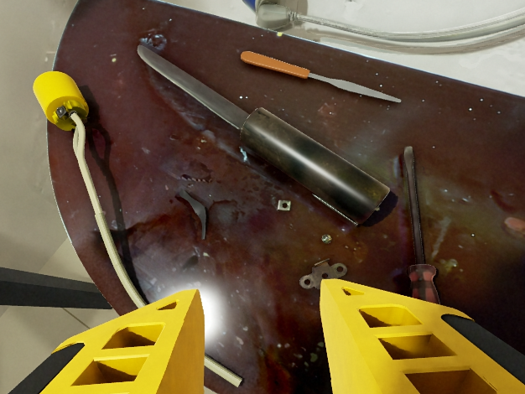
| point [80, 60] side-to-side offset relative to the gripper | left 15.0 cm |
| point [223, 299] axial distance ahead of gripper | 8.6 cm |
| the large knife located at [369, 192] L/R of the fingertips | right |
| finger-to-yellow electrical connector located at [47, 85] gap | 25.0 cm |
